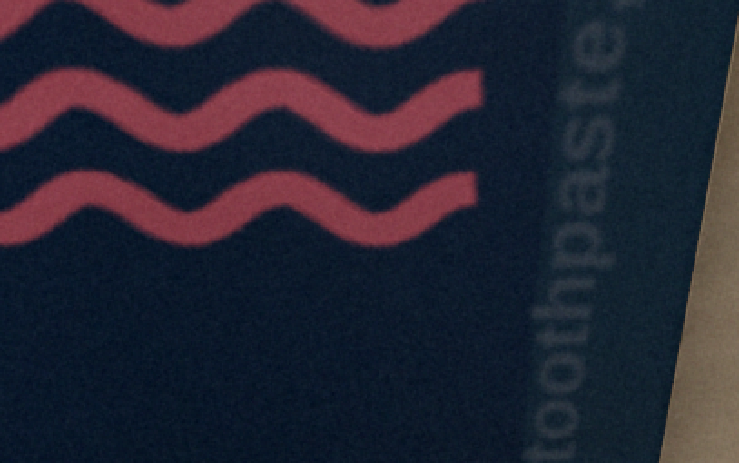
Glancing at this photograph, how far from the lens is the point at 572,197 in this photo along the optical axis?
0.080 m

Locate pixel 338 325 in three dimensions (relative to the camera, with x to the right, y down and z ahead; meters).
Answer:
(-0.002, 0.006, 0.085)

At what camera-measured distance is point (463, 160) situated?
7.8 centimetres

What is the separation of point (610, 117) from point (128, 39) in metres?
0.029

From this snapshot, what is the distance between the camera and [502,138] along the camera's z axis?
0.078 meters

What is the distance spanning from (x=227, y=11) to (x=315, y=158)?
0.011 metres

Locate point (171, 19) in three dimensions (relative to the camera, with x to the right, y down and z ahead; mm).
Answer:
(-11, -12, 74)

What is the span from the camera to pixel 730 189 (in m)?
0.112

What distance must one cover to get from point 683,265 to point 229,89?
0.031 metres

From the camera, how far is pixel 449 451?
3.57 inches

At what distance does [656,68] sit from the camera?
7.5cm

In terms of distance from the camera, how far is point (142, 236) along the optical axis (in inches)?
3.20

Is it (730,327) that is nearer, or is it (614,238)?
(614,238)

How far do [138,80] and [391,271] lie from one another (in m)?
0.020

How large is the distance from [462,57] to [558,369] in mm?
24

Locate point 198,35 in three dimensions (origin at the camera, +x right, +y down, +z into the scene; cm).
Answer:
(-1.0, -1.1, 7.4)

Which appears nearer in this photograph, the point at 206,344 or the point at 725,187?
the point at 206,344

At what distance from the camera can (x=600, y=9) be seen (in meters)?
0.073

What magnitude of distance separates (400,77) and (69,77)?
0.77 inches

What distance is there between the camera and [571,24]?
0.242 ft
